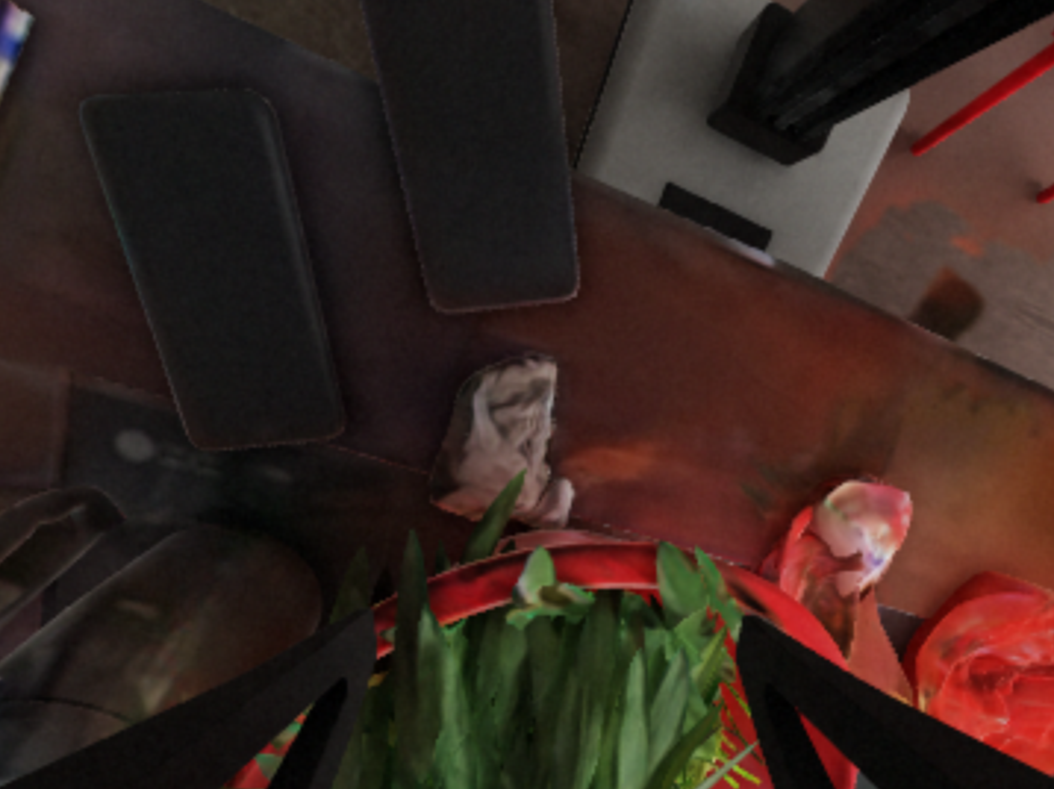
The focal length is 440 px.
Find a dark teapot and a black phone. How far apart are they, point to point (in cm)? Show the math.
Dark teapot: pixel (198, 643), depth ~ 20.1 cm
Black phone: pixel (499, 131), depth ~ 21.0 cm
Gap in the image plane ~ 27.7 cm
Depth gap = 21.0 - 20.1 = 0.9 cm
Straight-line distance = sqrt(gap in the image plane**2 + depth gap**2) = sqrt(27.7**2 + 0.9**2) = 27.7 cm
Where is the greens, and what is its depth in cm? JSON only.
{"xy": [669, 619], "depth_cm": 17.4}
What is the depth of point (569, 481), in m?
0.274
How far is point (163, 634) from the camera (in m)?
0.195
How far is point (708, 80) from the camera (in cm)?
65.5
